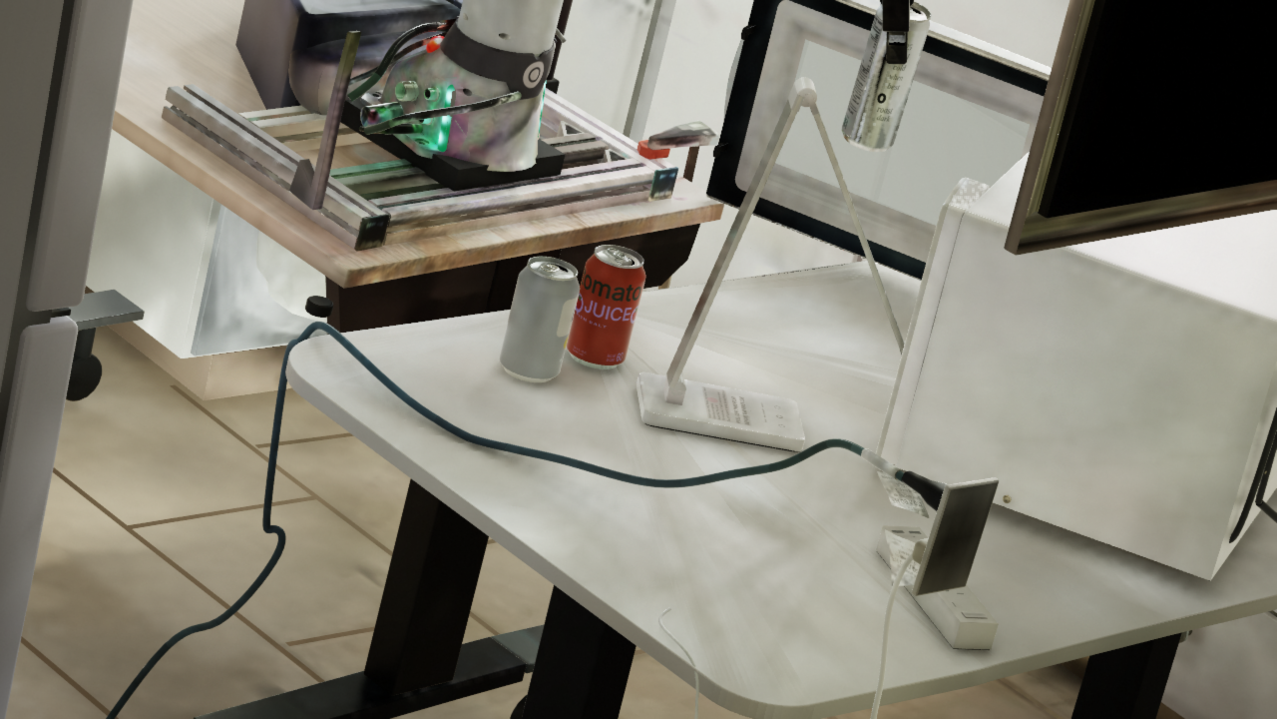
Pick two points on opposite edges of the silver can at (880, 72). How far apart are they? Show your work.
Real size ≈ 5.7 cm
Endpoints: (860, 67), (912, 82)
Size in the image = √((912 − 860)² + (82 − 67)²) = 54 px
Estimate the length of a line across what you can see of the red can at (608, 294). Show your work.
Real size ≈ 13.3 cm
Endpoints: (591, 367), (621, 246)
Size in the image = √((621 − 591)² + (367 − 246)²) = 125 px
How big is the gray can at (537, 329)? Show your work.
Real size ≈ 13.4 cm
Endpoints: (525, 381), (555, 257)
Size in the image = √((555 − 525)² + (381 − 257)²) = 128 px
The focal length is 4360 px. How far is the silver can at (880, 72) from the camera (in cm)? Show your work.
Depth = focal length × real size / size in the image = 4360 × 5.7 / 54 = 460.2 cm
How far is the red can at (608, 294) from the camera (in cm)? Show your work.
Depth = focal length × real size / size in the image = 4360 × 13.3 / 125 = 463.9 cm
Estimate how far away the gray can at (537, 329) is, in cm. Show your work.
Depth = focal length × real size / size in the image = 4360 × 13.4 / 128 = 456.4 cm
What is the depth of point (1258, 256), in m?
4.533
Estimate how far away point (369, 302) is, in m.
4.823
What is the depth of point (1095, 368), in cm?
444.8
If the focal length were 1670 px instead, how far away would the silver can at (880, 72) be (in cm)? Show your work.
Depth = focal length × real size / size in the image = 1670 × 5.7 / 54 = 176.3 cm
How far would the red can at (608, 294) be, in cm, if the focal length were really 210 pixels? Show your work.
Depth = focal length × real size / size in the image = 210 × 13.3 / 125 = 22.3 cm
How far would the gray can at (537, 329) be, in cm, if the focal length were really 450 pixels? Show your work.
Depth = focal length × real size / size in the image = 450 × 13.4 / 128 = 47.1 cm
